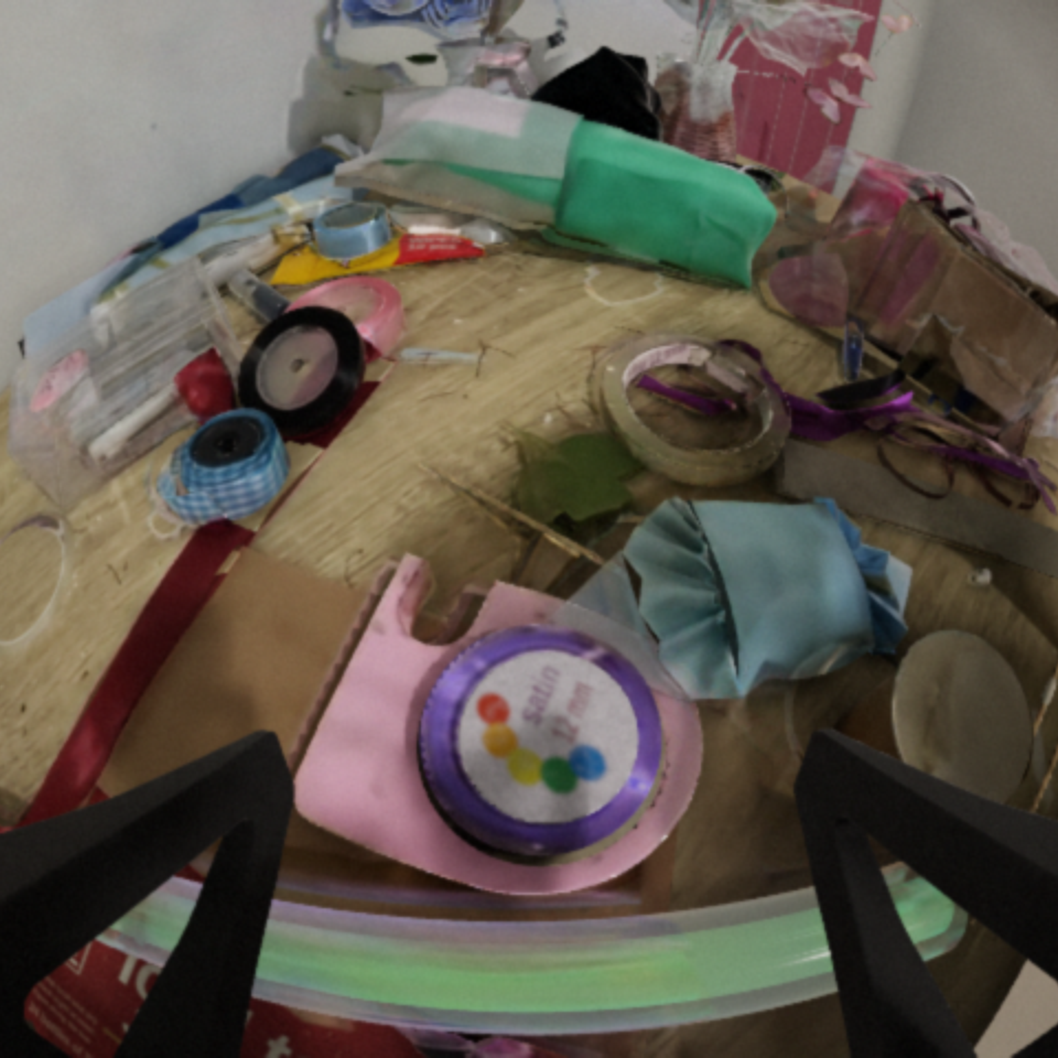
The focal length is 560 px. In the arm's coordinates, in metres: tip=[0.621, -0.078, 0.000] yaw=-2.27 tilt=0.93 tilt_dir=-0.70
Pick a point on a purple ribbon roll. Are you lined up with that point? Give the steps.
Purple ribbon roll: pixel (591, 739)
Where the gripper would land if lowered vertically: (543, 806)
Offset right in the picture ≈ 0.013 m
Offset up in the picture ≈ 0.019 m
Picture right, in the arm's axes = (cos(yaw), sin(yaw)) = (cos(-2.27), sin(-2.27)) = (-0.644, -0.765)
Picture up, in the arm's axes = (-sin(yaw), cos(yaw)) = (0.765, -0.644)
Move = offset right · picture right + offset up · picture up = 0.013 · (-0.644, -0.765) + 0.019 · (0.765, -0.644) = (0.006, -0.022) m
Goal = tip + move = (0.621, -0.078) + (0.006, -0.022) = (0.627, -0.100) m
Length of the move = √(0.006² + (-0.022)²) = 0.023 m
Lined up (within 0.02 m)? 0.023 ≥ 0.02, so no
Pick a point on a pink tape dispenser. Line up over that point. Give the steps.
Pink tape dispenser: pixel (369, 730)
Where the gripper would land if lowered vertically: (543, 806)
Offset right in the picture ≈ -0.054 m
Offset up in the picture ≈ 0.022 m
Picture right, in the arm's axes = (cos(yaw), sin(yaw)) = (cos(-2.27), sin(-2.27)) = (-0.644, -0.765)
Picture up, in the arm's axes = (-sin(yaw), cos(yaw)) = (0.765, -0.644)
Move = offset right · picture right + offset up · picture up = -0.054 · (-0.644, -0.765) + 0.022 · (0.765, -0.644) = (0.052, 0.027) m
Goal = tip + move = (0.621, -0.078) + (0.052, 0.027) = (0.673, -0.051) m
Length of the move = √(0.052² + 0.027²) = 0.059 m
Lined up before moving (within 0.02 m)? 0.059 ≥ 0.02, so no
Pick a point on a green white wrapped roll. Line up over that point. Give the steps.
Green white wrapped roll: pixel (468, 137)
Where the gripper would land if lowered vertically: (543, 806)
Offset right in the picture ≈ -0.046 m
Offset up in the picture ≈ 0.338 m
Picture right, in the arm's axes = (cos(yaw), sin(yaw)) = (cos(-2.27), sin(-2.27)) = (-0.644, -0.765)
Picture up, in the arm's axes = (-sin(yaw), cos(yaw)) = (0.765, -0.644)
Move = offset right · picture right + offset up · picture up = -0.046 · (-0.644, -0.765) + 0.338 · (0.765, -0.644) = (0.288, -0.182) m
Goal = tip + move = (0.621, -0.078) + (0.288, -0.182) = (0.909, -0.260) m
Length of the move = √(0.288² + (-0.182)²) = 0.341 m
Lined up before moving (within 0.02 m)? 0.341 ≥ 0.02, so no
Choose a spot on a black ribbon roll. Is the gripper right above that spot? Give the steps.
Black ribbon roll: pixel (296, 362)
Where the gripper would land if lowered vertically: (543, 806)
Offset right in the picture ≈ -0.127 m
Offset up in the picture ≈ 0.201 m
Picture right, in the arm's axes = (cos(yaw), sin(yaw)) = (cos(-2.27), sin(-2.27)) = (-0.644, -0.765)
Picture up, in the arm's axes = (-sin(yaw), cos(yaw)) = (0.765, -0.644)
Move = offset right · picture right + offset up · picture up = -0.127 · (-0.644, -0.765) + 0.201 · (0.765, -0.644) = (0.236, -0.032) m
Goal = tip + move = (0.621, -0.078) + (0.236, -0.032) = (0.857, -0.110) m
Length of the move = √(0.236² + (-0.032)²) = 0.238 m
Lined up (within 0.02 m)? 0.238 ≥ 0.02, so no
